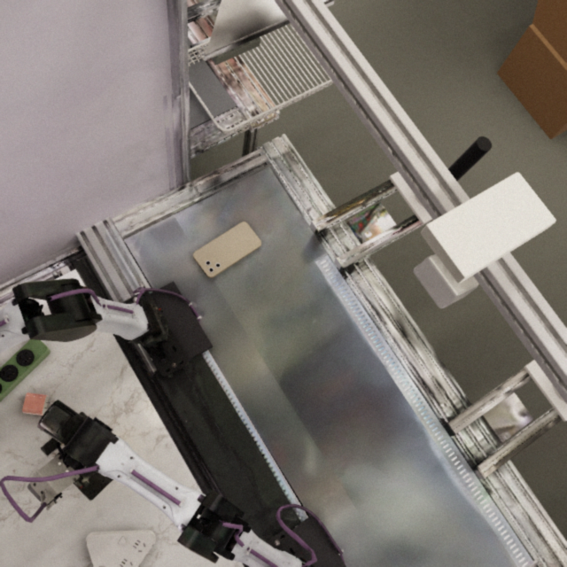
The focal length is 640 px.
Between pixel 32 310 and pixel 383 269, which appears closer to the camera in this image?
pixel 32 310

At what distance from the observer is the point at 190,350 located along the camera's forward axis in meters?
1.46

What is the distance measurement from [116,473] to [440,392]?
2.672ft

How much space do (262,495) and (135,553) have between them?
0.933 feet

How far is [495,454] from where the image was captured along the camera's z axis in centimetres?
145.6

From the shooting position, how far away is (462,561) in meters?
1.40

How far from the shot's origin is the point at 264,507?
1385 mm

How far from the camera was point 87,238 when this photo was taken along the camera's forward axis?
1536 mm

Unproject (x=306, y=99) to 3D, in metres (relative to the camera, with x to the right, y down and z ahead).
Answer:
(0.093, -0.757, 2.647)

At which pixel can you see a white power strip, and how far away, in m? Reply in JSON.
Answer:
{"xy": [110, 545], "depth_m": 1.289}

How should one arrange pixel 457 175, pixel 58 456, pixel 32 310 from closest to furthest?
pixel 32 310
pixel 58 456
pixel 457 175

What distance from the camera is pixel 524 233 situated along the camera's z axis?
0.54 meters

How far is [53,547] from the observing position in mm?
1314

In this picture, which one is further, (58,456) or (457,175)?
(457,175)

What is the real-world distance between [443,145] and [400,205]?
0.35m

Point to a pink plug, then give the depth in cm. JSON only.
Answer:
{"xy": [40, 400], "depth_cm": 137.7}

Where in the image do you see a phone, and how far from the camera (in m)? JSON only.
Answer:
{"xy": [212, 260], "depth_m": 1.540}

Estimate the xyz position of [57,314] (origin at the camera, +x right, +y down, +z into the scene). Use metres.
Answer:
(-0.367, 0.051, 1.042)

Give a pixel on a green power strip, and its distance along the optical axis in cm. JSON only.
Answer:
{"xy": [11, 376], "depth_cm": 138.2}

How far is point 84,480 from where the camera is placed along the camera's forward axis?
1.18 meters

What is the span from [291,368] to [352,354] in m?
0.15
